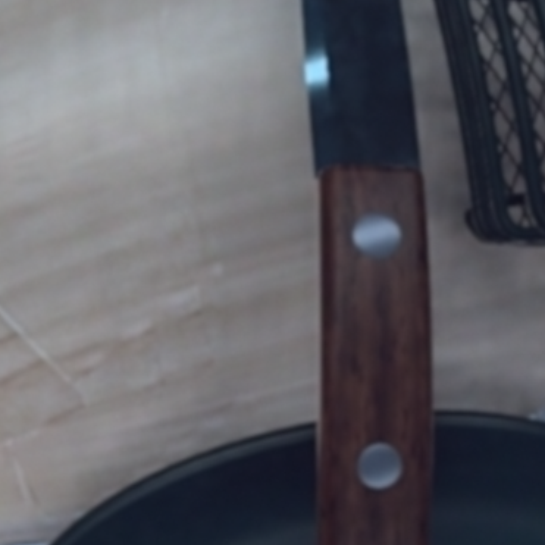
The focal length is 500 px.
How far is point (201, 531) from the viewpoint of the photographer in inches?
3.79

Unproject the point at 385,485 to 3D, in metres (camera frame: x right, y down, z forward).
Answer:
(0.013, 0.024, 0.053)

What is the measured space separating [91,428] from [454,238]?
98 mm

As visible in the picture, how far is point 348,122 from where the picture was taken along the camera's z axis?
0.067 m

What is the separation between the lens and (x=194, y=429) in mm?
112

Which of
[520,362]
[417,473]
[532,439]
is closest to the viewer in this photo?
[417,473]

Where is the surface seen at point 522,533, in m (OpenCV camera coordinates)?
(0.061, 0.061, 0.098)

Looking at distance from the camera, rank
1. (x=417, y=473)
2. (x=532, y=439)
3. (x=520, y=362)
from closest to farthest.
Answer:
(x=417, y=473) → (x=532, y=439) → (x=520, y=362)

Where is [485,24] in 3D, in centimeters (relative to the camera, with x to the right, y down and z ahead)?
(5.3, -6.5, 11.0)

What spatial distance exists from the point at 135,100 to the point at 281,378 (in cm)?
7.4

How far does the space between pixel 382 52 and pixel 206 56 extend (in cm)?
5.6

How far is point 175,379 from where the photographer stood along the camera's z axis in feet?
0.369

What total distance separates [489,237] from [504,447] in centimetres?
4.1

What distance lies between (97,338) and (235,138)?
0.184ft

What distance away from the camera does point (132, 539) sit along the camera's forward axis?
0.092m

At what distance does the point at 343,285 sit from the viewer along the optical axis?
58 mm

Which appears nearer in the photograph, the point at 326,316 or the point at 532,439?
the point at 326,316

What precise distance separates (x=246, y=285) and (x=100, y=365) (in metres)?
0.040

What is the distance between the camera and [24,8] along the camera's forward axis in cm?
11.3

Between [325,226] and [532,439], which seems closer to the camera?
[325,226]

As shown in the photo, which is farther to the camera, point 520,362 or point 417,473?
point 520,362

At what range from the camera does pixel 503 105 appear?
0.362 ft

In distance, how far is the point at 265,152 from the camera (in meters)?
0.112
